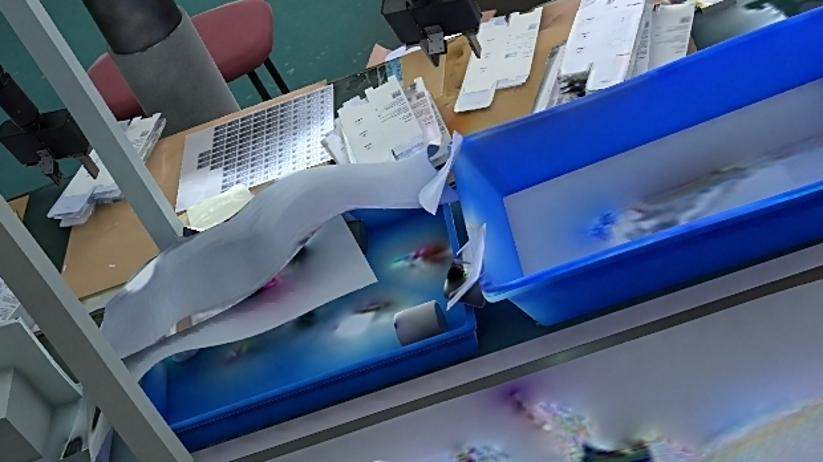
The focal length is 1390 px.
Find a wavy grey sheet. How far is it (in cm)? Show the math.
Pixel: (239, 256)
Endpoints: (103, 321), (439, 146)
Span in pixels = sqrt((439 - 103)**2 + (321 - 146)**2) = 379 px
True span ~ 58.7 cm
Depth = focal length * true span / span in pixels = 1390 * 58.7 / 379 = 215.3 cm
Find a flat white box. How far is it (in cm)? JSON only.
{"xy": [502, 64], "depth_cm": 245.5}
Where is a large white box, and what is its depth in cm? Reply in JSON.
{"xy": [7, 442], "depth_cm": 197.9}
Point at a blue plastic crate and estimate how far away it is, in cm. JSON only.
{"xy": [598, 286], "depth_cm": 189.3}
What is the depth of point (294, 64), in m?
4.223
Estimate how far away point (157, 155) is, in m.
2.640
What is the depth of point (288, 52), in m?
4.291
